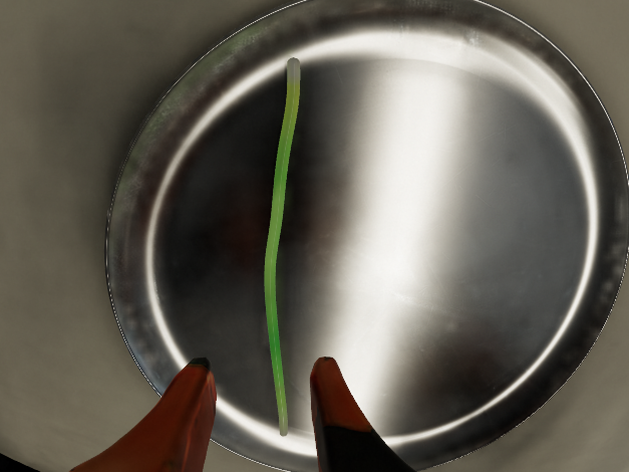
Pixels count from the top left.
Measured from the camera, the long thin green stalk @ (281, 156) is 14 centimeters away.
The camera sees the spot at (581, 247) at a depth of 17 centimeters.
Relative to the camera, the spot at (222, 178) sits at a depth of 15 centimeters.
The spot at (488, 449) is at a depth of 23 centimeters.
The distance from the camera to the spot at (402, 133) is 15 centimeters.
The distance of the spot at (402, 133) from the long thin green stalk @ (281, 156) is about 5 centimeters.
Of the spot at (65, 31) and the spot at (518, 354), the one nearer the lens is the spot at (65, 31).
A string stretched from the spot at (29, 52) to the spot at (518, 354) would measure 30 centimeters.
